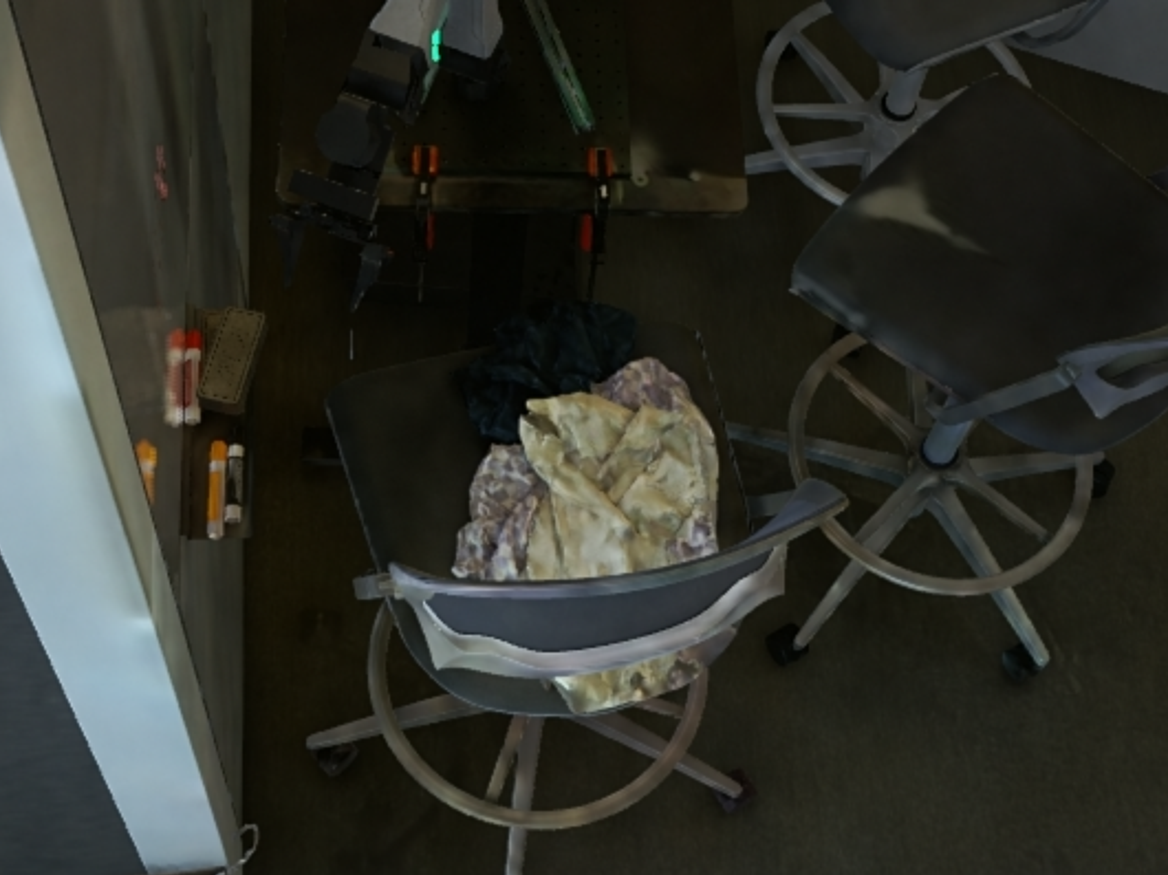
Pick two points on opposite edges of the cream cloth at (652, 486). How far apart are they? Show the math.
True size ≈ 22.1 cm
Endpoints: (542, 485), (718, 488)
Size in the image = √((718 - 542)² + (488 - 485)²) = 176 px
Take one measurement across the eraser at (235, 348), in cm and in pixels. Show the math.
True size ≈ 12.9 cm
Endpoints: (215, 412), (248, 311)
Size in the image = √((248 - 215)² + (412 - 311)²) = 106 px
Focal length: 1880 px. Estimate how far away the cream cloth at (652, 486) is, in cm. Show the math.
Distance = focal length × true size / size in the image = 1880 × 22.1 / 176 = 236.1 cm
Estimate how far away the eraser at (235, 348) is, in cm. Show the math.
Distance = focal length × true size / size in the image = 1880 × 12.9 / 106 = 228.8 cm
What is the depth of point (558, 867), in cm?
291.7
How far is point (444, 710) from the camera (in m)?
2.85
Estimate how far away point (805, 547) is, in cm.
320.9
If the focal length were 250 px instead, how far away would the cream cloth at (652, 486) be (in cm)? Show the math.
Distance = focal length × true size / size in the image = 250 × 22.1 / 176 = 31.4 cm
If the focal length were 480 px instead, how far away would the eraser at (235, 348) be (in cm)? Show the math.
Distance = focal length × true size / size in the image = 480 × 12.9 / 106 = 58.4 cm
